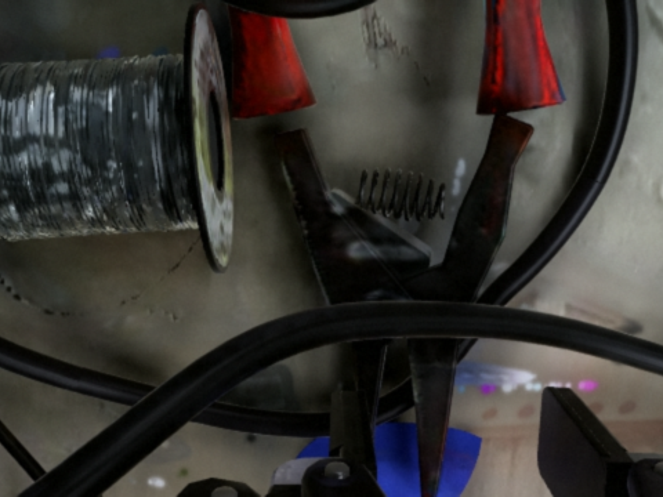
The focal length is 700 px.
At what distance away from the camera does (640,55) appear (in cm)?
16.4

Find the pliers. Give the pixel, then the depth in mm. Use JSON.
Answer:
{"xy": [515, 65], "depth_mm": 137}

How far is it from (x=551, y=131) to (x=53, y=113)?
4.35 inches

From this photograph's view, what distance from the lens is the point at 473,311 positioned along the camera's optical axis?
0.146 m

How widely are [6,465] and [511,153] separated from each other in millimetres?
148

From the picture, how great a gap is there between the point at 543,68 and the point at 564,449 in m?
0.079

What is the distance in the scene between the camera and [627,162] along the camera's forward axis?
17.0cm

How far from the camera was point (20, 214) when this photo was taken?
128 millimetres

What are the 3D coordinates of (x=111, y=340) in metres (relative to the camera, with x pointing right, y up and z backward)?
(-0.055, -0.023, -0.176)

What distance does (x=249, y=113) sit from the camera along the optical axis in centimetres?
15.2

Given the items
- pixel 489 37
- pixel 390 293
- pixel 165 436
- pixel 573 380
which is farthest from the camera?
pixel 573 380

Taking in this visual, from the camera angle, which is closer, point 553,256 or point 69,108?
point 69,108

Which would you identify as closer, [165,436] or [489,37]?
[165,436]

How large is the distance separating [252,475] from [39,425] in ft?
0.183

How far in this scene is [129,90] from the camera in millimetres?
124

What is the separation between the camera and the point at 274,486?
125mm

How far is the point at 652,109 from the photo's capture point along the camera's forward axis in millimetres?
167

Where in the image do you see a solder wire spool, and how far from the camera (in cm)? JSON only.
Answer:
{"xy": [17, 141], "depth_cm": 12.2}

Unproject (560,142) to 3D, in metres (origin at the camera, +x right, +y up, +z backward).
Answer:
(0.055, 0.025, -0.168)
